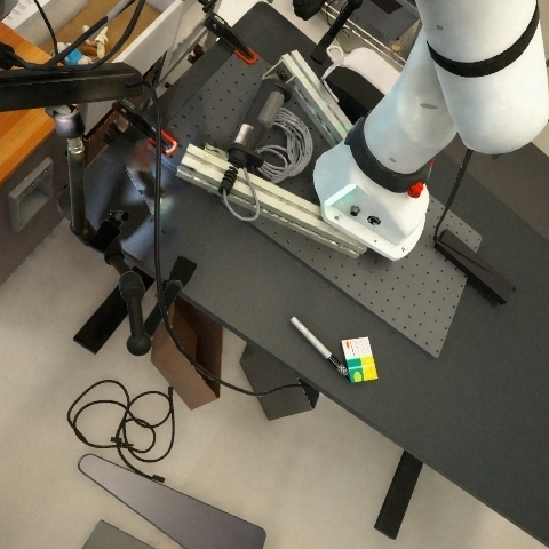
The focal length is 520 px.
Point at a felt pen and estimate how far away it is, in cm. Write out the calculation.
Pixel: (337, 366)
Endpoints: (291, 318), (349, 376)
Apparent size = √((349 - 291)² + (376 - 318)²) = 82 px
Physical size ≈ 13.4 cm
Distance = focal length × physical size / apparent size = 520 × 13.4 / 82 = 85.0 cm
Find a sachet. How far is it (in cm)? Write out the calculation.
Pixel: (356, 358)
Endpoints: (354, 338), (364, 380)
Apparent size = √((364 - 354)² + (380 - 338)²) = 43 px
Physical size ≈ 7.0 cm
Distance = focal length × physical size / apparent size = 520 × 7.0 / 43 = 84.7 cm
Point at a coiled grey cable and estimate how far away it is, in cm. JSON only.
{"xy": [293, 169], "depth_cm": 89.7}
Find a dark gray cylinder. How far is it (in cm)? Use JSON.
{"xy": [245, 143], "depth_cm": 83.9}
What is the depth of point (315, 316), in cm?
85.1
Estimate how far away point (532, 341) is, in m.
1.058
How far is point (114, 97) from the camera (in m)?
0.496
